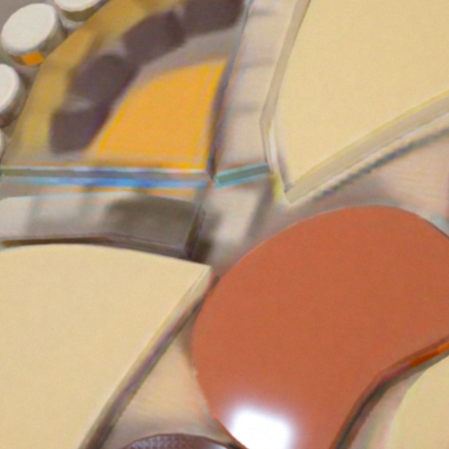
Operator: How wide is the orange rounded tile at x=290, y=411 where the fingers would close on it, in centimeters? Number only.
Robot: 3.0
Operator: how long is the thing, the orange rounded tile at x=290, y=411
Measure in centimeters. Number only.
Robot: 4.4
